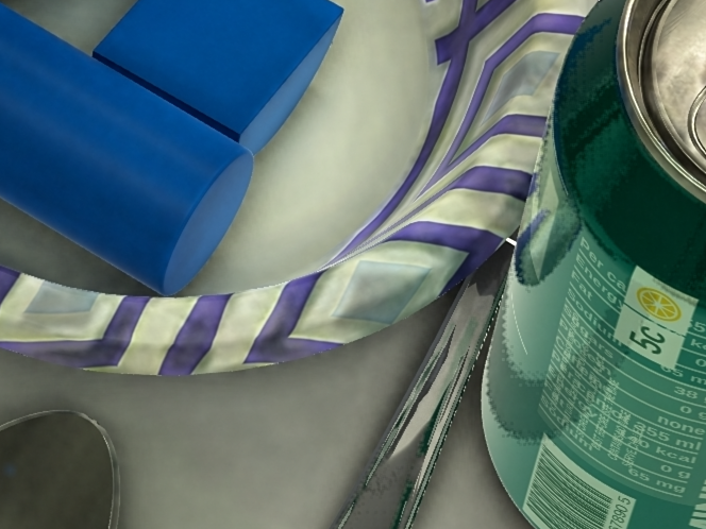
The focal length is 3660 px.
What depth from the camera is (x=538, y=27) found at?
0.61 meters

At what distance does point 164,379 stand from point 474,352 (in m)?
0.05

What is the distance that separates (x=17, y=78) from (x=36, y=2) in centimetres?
4.6

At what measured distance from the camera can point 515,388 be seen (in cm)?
57.8

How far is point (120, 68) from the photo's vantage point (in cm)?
61.7

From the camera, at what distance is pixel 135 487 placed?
1.992ft

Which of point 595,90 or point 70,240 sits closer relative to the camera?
point 595,90

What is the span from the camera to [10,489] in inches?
23.18

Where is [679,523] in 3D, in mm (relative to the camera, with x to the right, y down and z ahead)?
(51, 40, 573)

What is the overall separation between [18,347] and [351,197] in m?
0.08

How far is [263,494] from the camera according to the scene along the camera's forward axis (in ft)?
2.00

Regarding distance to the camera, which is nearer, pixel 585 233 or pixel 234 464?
pixel 585 233

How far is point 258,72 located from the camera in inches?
24.48

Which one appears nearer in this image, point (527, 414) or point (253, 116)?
point (527, 414)

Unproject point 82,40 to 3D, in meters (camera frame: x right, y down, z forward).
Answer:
(-0.048, -0.039, 0.644)

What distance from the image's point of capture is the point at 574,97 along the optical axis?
522mm

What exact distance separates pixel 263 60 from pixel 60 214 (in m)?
0.05

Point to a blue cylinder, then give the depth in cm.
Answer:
[36,139], 60.2 cm
